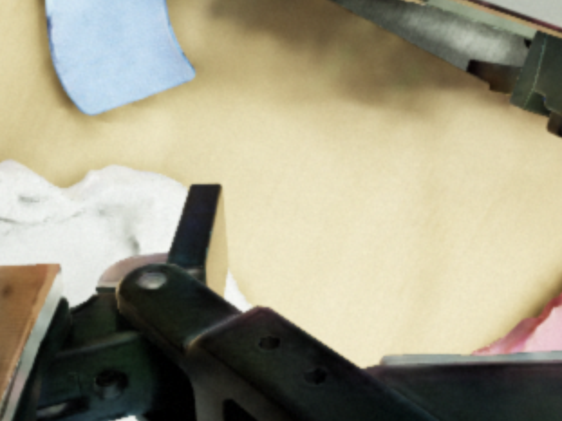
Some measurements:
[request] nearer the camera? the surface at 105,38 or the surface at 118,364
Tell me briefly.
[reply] Going with the surface at 118,364.
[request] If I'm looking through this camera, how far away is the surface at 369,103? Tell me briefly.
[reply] Depth: 15.9 in.
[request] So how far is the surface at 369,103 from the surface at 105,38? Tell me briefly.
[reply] Somewhere around 5.9 in.
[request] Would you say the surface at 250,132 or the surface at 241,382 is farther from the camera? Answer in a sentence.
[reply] The farther one is the surface at 250,132.
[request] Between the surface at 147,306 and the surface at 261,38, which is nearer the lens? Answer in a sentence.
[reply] The closer one is the surface at 147,306.
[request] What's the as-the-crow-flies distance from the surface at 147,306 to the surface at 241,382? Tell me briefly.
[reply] Somewhere around 1.0 in.
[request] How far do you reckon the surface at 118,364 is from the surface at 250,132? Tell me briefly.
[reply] Roughly 11.6 in.
